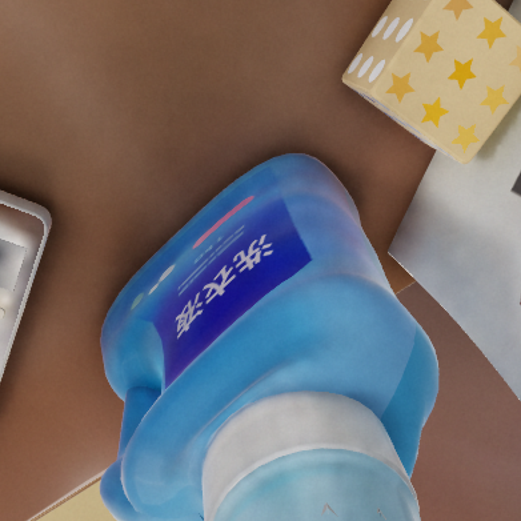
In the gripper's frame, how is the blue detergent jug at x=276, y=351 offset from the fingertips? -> The TCP reaches the blue detergent jug at x=276, y=351 after a tool-frame translation of 0.8 centimeters right, 6.2 centimeters down and 7.4 centimeters forward.
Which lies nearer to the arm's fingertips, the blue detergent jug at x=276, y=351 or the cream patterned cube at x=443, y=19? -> Comparing distances from the fingertips to the blue detergent jug at x=276, y=351 and to the cream patterned cube at x=443, y=19, the shorter one belongs to the blue detergent jug.
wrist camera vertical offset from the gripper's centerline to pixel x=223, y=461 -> Viewed through the wrist-mounted camera, pixel x=223, y=461 is displaced vertically from the gripper's boresight by 7.9 centimeters down.
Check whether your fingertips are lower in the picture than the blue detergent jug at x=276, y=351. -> No.
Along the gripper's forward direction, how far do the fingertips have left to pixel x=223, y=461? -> The remaining forward travel before the fingers are even with pixel x=223, y=461 is 4.0 centimeters.
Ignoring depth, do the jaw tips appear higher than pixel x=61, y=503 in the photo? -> Yes.
